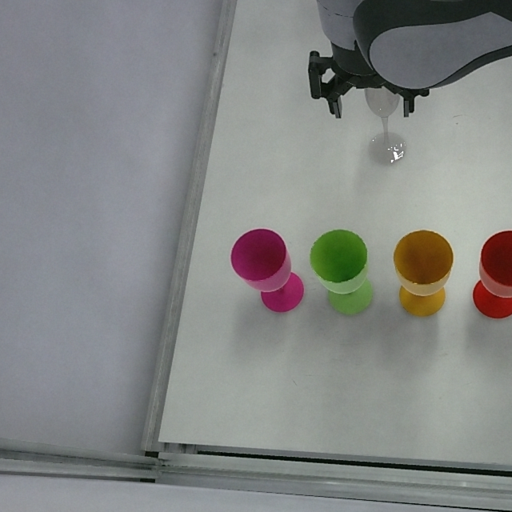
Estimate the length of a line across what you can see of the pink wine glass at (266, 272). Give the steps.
Actual size ≈ 7.6 cm
Edge pixels: (251, 286), (288, 253)
Apparent size = sqrt((288 - 251)^2 + (286 - 253)^2) = 50 px
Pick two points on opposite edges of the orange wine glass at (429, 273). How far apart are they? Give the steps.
Actual size ≈ 7.3 cm
Edge pixels: (397, 273), (450, 273)
Apparent size = 450 - 397 = 53 px
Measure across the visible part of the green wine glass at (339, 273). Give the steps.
Actual size ≈ 7.5 cm
Edge pixels: (321, 283), (367, 260)
Apparent size = sqrt((367 - 321)^2 + (283 - 260)^2) = 51 px
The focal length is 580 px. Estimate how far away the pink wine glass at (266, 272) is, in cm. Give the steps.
Depth = focal length * actual size / apparent size = 580 * 7.6 / 50 = 88.2 cm
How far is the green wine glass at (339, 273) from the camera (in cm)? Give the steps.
Depth = focal length * actual size / apparent size = 580 * 7.5 / 51 = 85.3 cm
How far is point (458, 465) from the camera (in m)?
0.912
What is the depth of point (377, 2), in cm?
43.3
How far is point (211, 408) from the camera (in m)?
0.938
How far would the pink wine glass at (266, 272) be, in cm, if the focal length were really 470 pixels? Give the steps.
Depth = focal length * actual size / apparent size = 470 * 7.6 / 50 = 71.4 cm
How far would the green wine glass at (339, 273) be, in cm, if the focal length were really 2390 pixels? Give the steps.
Depth = focal length * actual size / apparent size = 2390 * 7.5 / 51 = 351.5 cm
